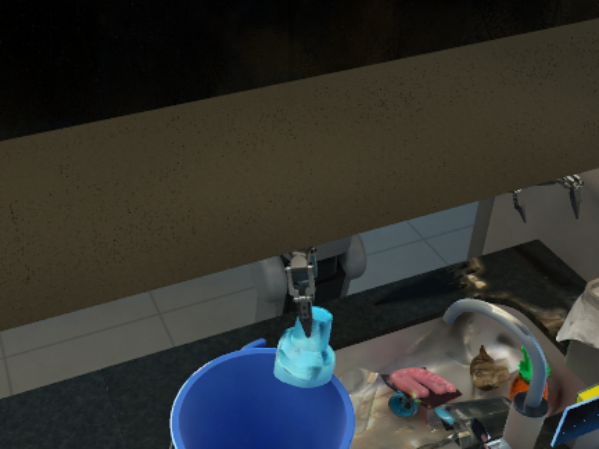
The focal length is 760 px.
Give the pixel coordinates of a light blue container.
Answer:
[296, 355]

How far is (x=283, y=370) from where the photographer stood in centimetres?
114.2

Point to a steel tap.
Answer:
(510, 442)

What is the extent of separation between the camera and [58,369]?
2718 mm

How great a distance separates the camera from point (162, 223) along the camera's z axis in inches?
29.38

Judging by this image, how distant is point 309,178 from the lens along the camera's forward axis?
32.09 inches

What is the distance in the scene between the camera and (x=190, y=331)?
9.476 feet

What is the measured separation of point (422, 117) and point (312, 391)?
21.61 inches

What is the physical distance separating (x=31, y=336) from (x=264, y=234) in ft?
7.771

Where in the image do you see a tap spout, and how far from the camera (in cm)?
(502, 319), 124.8 cm

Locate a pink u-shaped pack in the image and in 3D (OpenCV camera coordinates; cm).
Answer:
(424, 385), at (27.5, 35.6, 169.3)

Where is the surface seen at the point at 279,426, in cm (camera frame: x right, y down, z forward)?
(-3.6, 36.0, 135.1)

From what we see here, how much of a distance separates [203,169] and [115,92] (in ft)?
0.535

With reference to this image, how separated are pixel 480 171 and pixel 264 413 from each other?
27.14 inches

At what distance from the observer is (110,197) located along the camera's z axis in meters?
0.780

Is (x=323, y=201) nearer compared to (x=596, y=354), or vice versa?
(x=323, y=201)

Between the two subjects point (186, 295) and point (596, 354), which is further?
point (186, 295)

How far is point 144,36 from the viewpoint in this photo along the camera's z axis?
870mm

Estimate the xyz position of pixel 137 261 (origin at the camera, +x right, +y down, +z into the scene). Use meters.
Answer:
(-0.150, 0.034, 0.700)

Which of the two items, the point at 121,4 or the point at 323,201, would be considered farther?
the point at 121,4

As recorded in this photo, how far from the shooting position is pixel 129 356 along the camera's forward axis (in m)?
2.777

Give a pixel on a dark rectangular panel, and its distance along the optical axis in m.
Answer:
[592,408], 1.172 m
